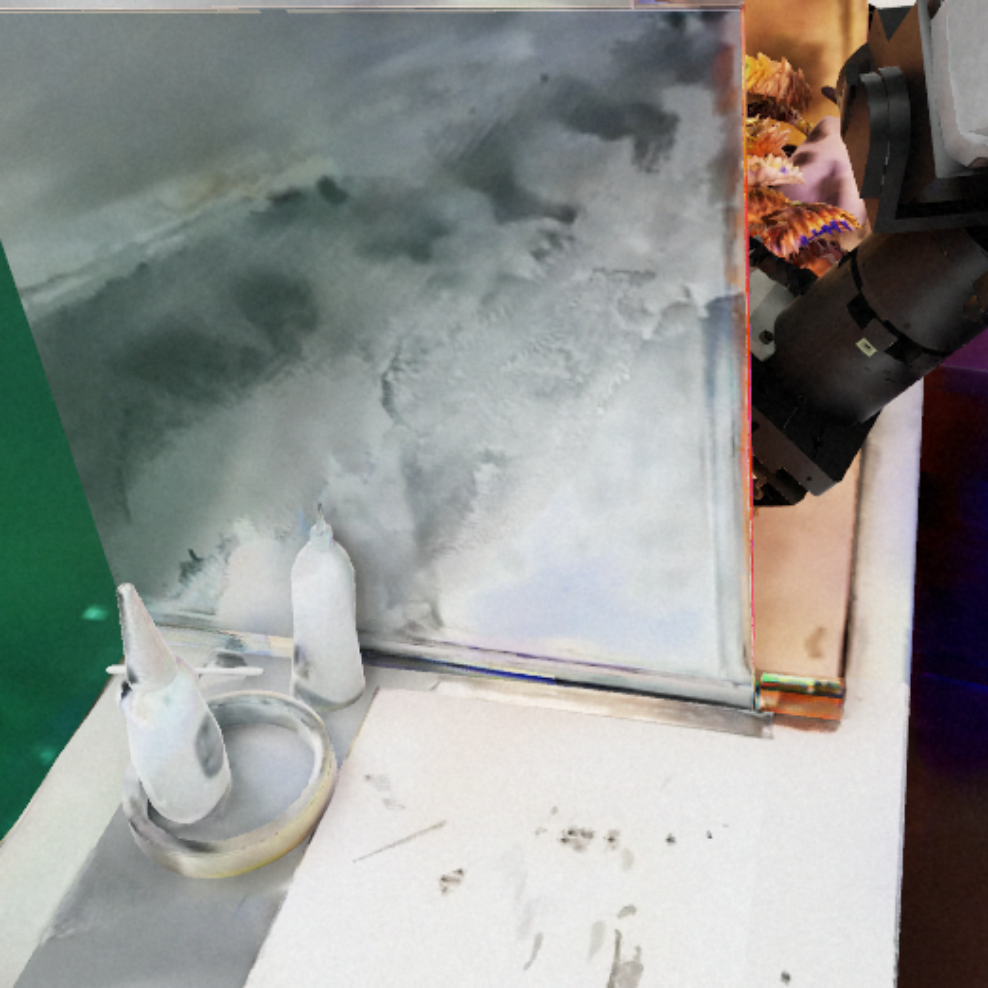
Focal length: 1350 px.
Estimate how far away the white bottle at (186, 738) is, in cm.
53.1
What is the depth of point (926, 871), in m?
1.347
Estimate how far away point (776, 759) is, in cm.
54.2
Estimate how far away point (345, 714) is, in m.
0.586
